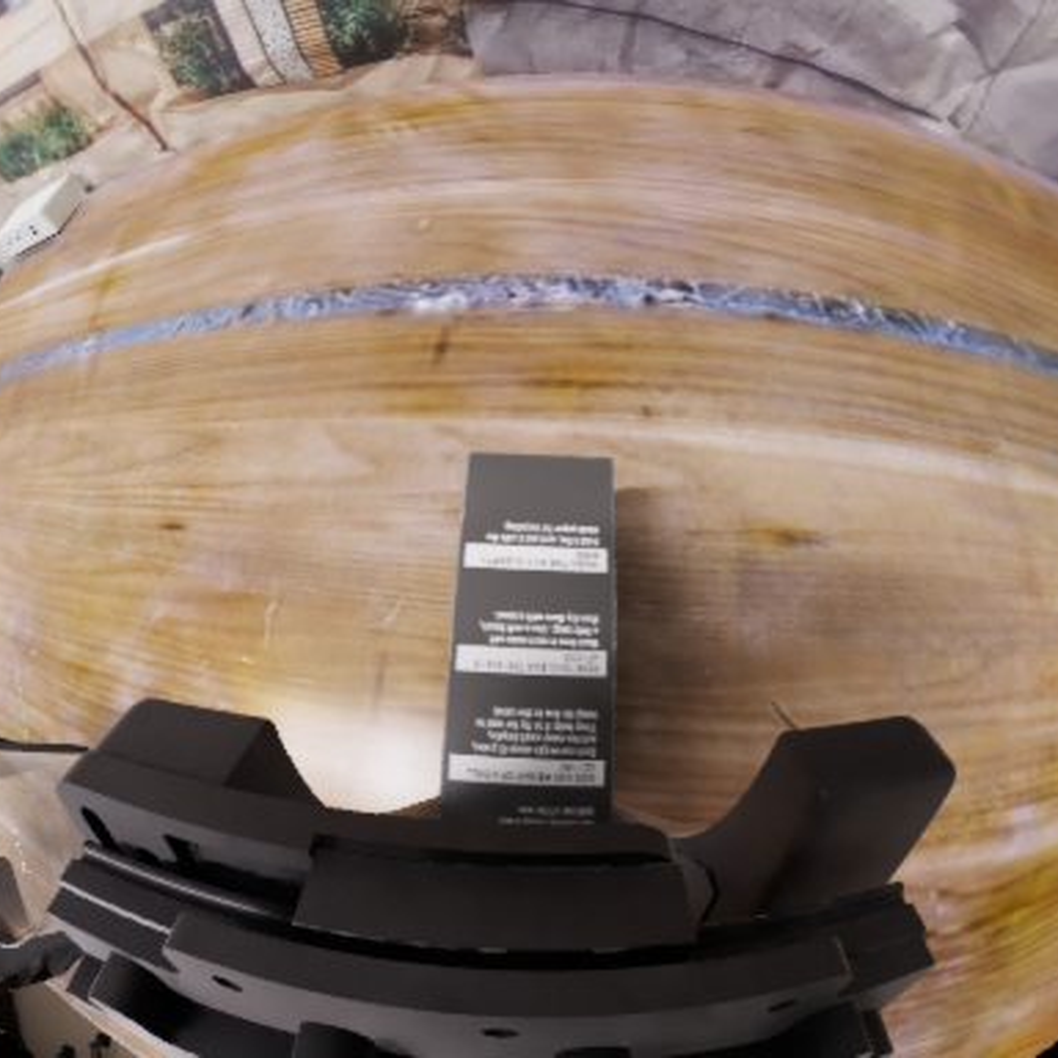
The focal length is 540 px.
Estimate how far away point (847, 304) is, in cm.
22.9
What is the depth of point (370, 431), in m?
0.236
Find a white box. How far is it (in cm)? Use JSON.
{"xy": [48, 210], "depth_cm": 36.8}
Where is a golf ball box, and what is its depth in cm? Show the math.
Location: (519, 621)
Endpoints: (449, 635), (616, 642)
Size in the image = √((616 − 449)² + (642 − 635)²) = 167 px
Real size ≈ 4.3 cm
Distance from the camera = focal length × real size ÷ size in the image = 540 × 4.3 ÷ 167 = 13.9 cm
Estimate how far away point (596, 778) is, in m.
0.123
